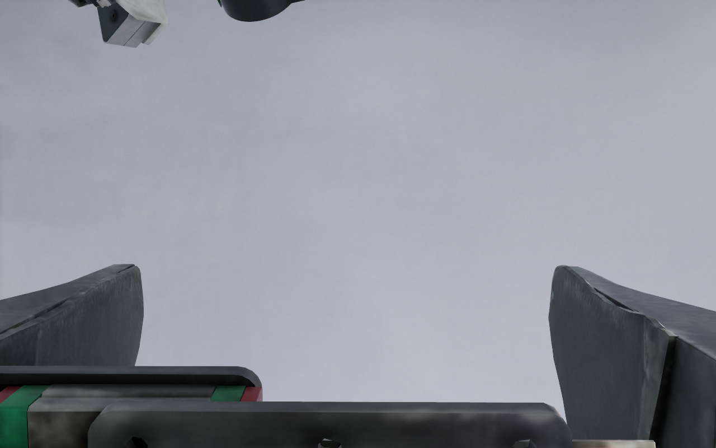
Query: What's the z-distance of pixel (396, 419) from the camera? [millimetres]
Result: 88 millimetres
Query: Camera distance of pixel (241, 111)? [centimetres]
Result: 91.4 centimetres
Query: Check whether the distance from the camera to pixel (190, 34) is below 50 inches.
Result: Yes
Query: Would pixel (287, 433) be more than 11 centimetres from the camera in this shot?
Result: No
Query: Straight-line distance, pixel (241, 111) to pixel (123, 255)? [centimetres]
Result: 20.4 centimetres
